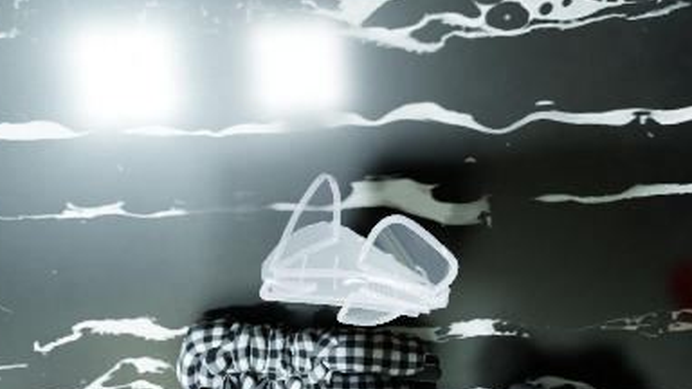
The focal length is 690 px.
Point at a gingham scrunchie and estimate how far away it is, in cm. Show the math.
Pixel: (368, 359)
Edge pixels: (176, 363), (435, 386)
Apparent span = √((435 - 176)² + (386 - 363)²) = 260 px
Actual span ≈ 9.6 cm
Distance = focal length · actual span / apparent span = 690 · 9.6 / 260 = 25.5 cm
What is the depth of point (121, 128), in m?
0.248
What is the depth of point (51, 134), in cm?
24.9
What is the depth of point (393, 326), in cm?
26.8
